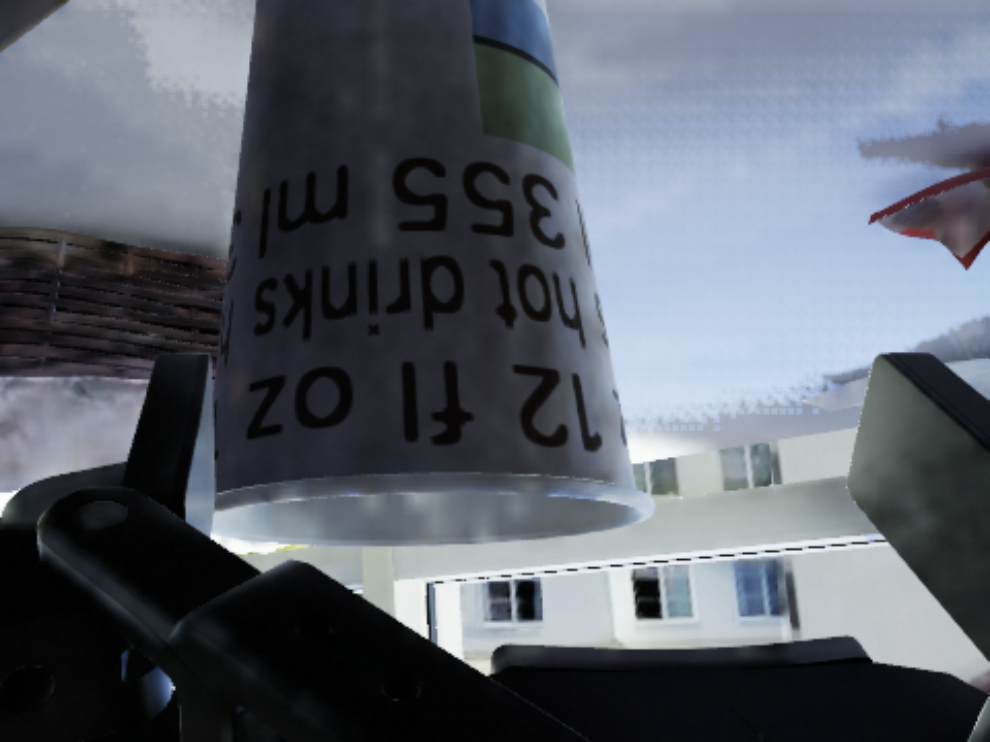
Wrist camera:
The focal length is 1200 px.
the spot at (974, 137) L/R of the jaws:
right
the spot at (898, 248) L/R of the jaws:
right
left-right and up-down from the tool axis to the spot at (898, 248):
right 18.5 centimetres, then down 6.9 centimetres
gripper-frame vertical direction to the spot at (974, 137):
down
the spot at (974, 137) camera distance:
34.1 centimetres
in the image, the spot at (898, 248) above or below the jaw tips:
above
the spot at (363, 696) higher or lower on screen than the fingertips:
lower
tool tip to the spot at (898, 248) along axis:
25.1 centimetres
